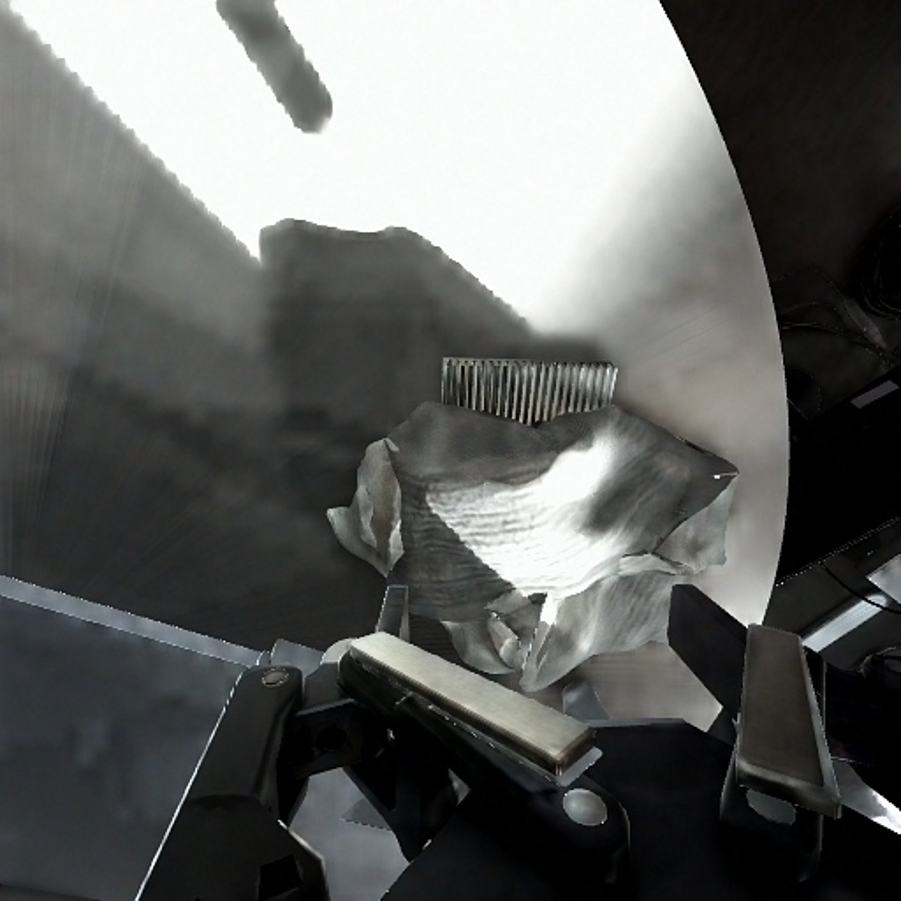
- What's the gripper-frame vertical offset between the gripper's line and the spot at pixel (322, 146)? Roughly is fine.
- Aligning the fingers with the spot at pixel (322, 146), as seen in the wrist camera, takes a vertical move of 16 centimeters up.
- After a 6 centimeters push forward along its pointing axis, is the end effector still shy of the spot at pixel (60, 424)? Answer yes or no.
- yes
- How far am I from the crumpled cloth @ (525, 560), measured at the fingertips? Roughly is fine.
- The straight-line distance between the gripper tips and the crumpled cloth @ (525, 560) is 3 centimeters.
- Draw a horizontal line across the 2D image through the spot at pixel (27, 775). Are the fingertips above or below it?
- The fingertips appear above the spot at pixel (27, 775) in the 2D image.
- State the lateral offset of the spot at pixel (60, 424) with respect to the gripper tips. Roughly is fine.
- The lateral shift required before the jaws line up with the spot at pixel (60, 424) is 22 centimeters left.
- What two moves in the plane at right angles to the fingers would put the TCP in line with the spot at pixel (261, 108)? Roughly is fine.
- To point right at the spot at pixel (261, 108), I need to shift 10 centimeters left and 17 centimeters up.
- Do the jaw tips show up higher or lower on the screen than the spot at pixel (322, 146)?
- The jaw tips are lower in the picture.
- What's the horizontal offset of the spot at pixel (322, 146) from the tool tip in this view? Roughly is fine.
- The lateral offset of the spot at pixel (322, 146) from the gripper fingertips is 8 centimeters left.
